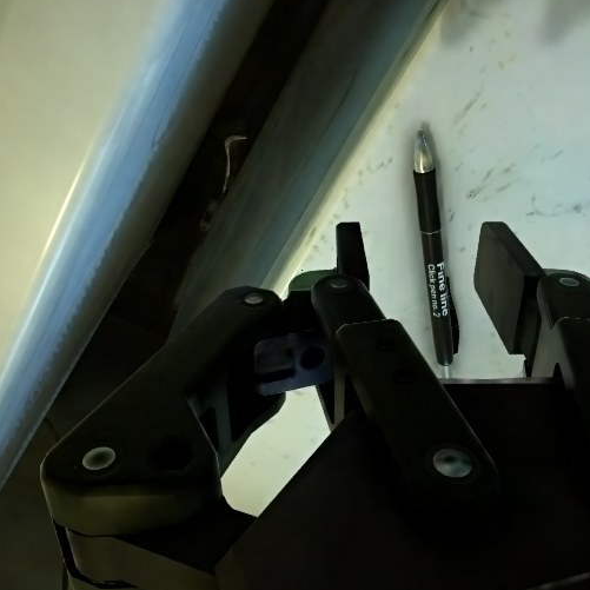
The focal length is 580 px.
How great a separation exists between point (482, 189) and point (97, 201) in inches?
7.29

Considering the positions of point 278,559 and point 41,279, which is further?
point 41,279

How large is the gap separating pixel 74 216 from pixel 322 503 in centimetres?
17.1

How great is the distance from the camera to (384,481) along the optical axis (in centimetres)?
7.9

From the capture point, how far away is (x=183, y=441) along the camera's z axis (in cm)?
8.5

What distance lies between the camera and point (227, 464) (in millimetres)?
114

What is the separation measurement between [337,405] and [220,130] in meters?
1.18

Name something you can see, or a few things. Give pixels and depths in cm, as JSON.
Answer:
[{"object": "black pen", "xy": [445, 325], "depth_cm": 31.8}]

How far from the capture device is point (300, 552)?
0.07m

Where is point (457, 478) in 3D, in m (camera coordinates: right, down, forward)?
(0.020, 0.022, 0.071)

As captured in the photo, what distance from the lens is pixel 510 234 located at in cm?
15.2

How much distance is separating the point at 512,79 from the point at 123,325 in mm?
1276

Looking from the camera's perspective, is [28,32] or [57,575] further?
[57,575]

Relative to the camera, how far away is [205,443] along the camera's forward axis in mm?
85

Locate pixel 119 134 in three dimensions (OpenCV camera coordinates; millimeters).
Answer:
(-61, -56, 203)

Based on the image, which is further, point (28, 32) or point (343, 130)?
point (343, 130)

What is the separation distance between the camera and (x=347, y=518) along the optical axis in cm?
7.5

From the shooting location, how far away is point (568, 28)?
0.835ft
